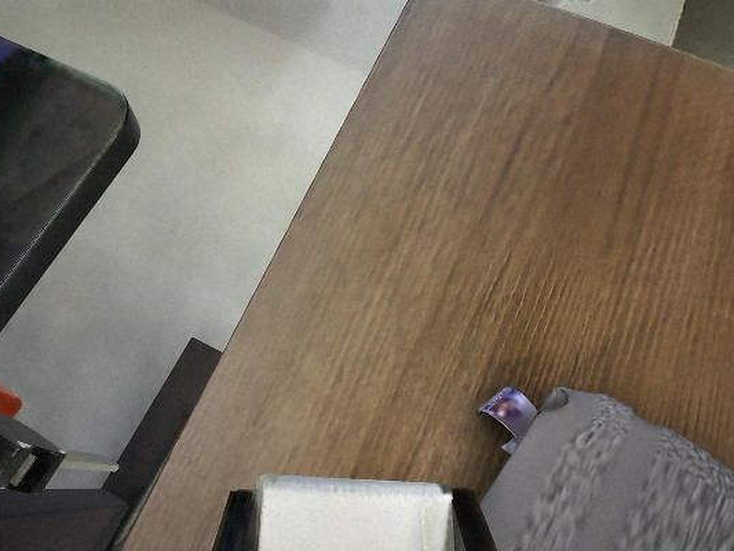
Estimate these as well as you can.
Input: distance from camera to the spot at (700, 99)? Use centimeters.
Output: 31.3 centimeters
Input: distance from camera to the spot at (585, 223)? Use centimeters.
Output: 28.2 centimeters
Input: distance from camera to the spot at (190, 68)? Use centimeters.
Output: 115.2 centimeters
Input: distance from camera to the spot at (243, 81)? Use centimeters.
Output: 114.8 centimeters
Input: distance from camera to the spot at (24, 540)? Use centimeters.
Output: 54.8 centimeters
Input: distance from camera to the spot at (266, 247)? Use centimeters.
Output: 102.6 centimeters
